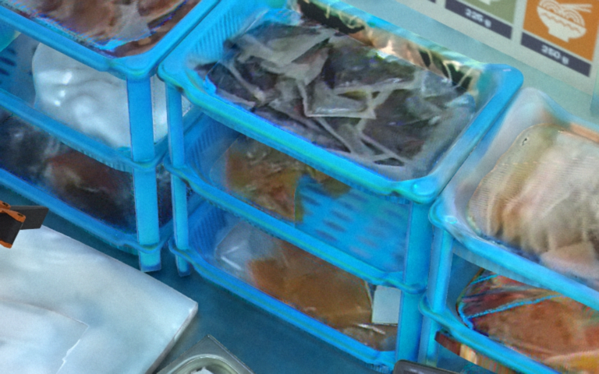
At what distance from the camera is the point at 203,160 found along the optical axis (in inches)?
72.95

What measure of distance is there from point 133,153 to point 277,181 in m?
0.15

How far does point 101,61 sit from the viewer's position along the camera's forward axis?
1737mm

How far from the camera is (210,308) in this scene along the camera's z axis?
75.98 inches

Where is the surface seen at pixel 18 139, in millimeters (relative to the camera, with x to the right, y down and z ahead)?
(-322, -54, 2051)

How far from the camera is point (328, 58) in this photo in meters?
1.76

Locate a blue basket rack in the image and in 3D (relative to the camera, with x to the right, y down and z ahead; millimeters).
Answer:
[358, 243], at (60, 57, 1818)

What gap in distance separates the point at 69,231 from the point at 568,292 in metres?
0.66

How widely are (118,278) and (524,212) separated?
510mm

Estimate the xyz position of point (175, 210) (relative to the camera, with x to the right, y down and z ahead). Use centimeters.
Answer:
(-12.9, 2.5, 187.0)

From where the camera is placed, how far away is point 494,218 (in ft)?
5.30

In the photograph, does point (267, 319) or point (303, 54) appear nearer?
point (303, 54)

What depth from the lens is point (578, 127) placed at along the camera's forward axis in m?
1.70

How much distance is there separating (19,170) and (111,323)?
0.24 meters

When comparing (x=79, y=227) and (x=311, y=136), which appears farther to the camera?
(x=79, y=227)

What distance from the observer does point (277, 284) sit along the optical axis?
76.17 inches

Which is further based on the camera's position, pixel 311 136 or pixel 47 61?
pixel 47 61

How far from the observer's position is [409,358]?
5.974ft
